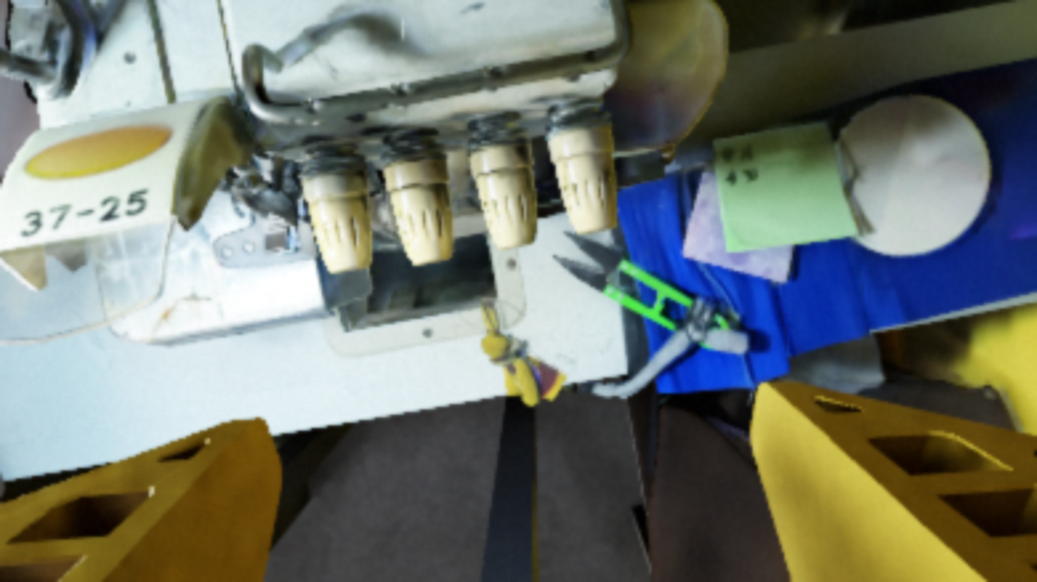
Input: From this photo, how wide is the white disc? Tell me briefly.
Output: Somewhere near 0.088 m.
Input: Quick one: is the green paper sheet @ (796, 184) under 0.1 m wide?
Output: yes
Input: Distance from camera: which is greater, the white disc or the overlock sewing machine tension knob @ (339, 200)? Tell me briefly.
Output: The white disc, by depth.
